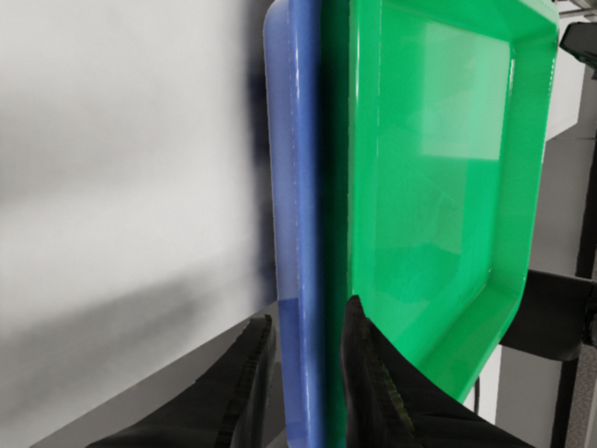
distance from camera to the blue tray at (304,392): 15.9 centimetres
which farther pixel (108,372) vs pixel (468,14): Pixel (468,14)
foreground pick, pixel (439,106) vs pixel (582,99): Pixel (439,106)
